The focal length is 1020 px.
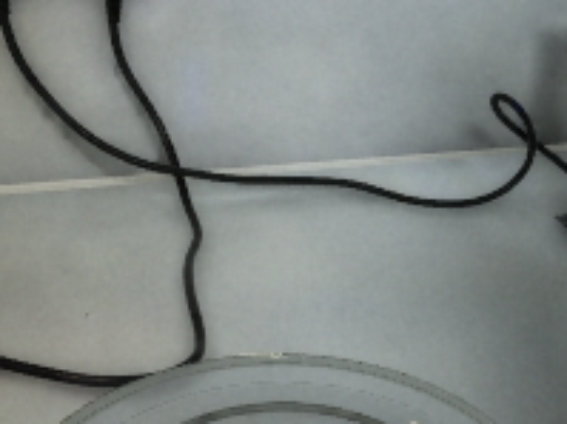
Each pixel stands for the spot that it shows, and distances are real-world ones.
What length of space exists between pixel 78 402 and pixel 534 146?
17.61 inches

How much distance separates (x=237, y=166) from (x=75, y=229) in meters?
0.166

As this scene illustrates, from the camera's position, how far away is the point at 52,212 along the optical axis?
820mm

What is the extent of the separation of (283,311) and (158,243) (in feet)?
0.425

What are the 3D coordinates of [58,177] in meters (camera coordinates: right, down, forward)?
(-0.176, -0.028, 0.859)

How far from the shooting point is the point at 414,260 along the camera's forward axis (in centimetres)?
77.9

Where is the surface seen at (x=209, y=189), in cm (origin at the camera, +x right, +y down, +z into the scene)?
(-6.0, -1.9, 87.6)

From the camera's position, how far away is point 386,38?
0.901 m

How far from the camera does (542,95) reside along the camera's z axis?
0.984 metres

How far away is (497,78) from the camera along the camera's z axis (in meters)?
0.958

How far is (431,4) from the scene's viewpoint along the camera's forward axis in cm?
90.1

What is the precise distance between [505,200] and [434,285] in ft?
0.599

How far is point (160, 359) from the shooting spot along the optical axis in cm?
64.5

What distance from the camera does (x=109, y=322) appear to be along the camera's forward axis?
0.680m
